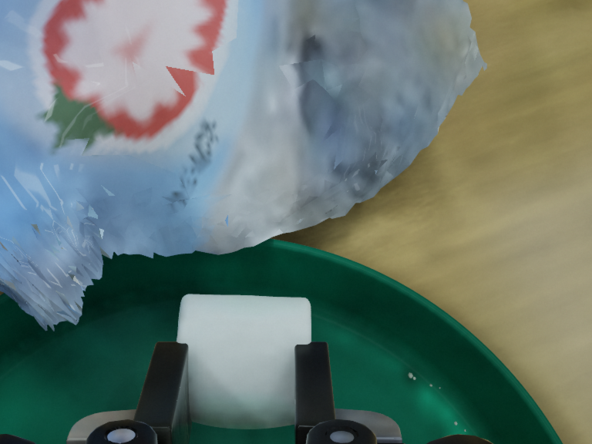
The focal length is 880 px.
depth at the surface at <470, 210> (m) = 0.262
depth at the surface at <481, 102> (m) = 0.278
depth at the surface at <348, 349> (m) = 0.237
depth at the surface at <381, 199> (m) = 0.262
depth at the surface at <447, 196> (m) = 0.264
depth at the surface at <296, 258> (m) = 0.231
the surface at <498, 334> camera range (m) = 0.247
